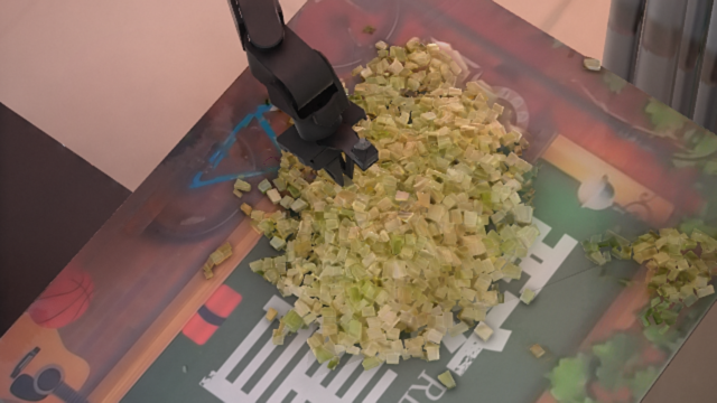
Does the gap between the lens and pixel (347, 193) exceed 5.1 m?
No.
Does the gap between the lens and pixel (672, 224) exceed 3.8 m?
No.
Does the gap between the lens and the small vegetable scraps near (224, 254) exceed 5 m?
No.
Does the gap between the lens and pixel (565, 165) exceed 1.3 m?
Yes.
